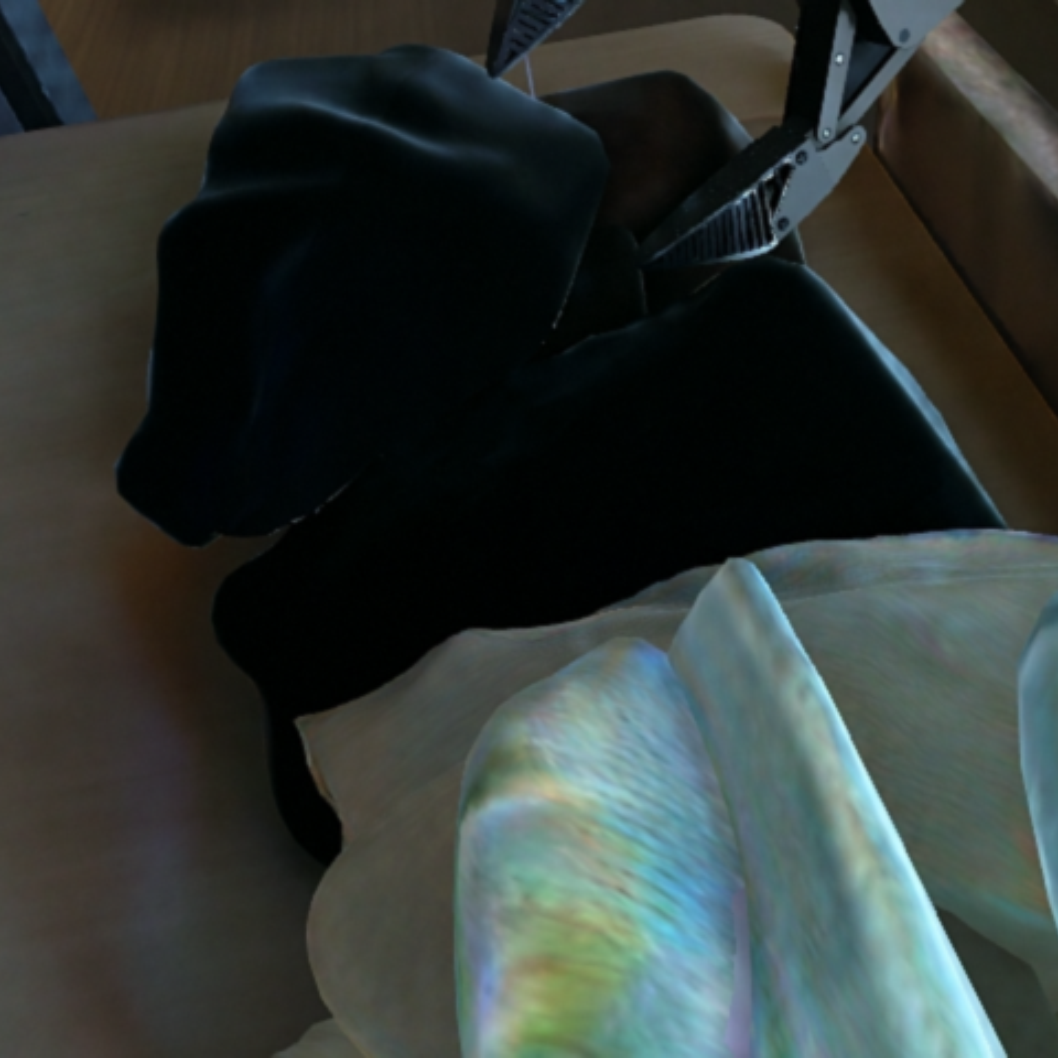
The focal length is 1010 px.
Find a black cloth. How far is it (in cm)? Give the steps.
Location: (342, 263)
Edge pixels: (167, 220), (487, 385)
Size in pixels = √((487 - 167)² + (385 - 220)²) = 360 px
True size ≈ 11.0 cm
Distance from the camera = focal length × true size / size in pixels = 1010 × 11.0 / 360 = 30.9 cm
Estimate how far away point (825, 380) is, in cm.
31.2
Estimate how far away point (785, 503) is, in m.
0.30
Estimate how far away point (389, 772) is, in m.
0.25
